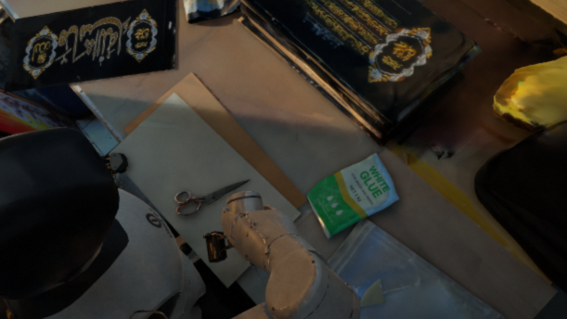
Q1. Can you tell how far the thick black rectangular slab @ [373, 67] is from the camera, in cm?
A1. Roughly 117.0 cm.

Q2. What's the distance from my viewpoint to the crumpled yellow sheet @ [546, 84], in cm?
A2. Depth: 113.8 cm.

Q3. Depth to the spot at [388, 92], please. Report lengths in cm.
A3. Close to 114.3 cm.

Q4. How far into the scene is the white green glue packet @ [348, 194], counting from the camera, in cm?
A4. It's 122.0 cm away.

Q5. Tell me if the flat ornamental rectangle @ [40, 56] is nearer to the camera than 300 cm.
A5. yes

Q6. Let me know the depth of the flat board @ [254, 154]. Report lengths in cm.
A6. About 130.8 cm.

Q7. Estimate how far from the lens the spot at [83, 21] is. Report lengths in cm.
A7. 154.6 cm.

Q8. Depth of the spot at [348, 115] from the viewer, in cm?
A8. Approximately 129.9 cm.

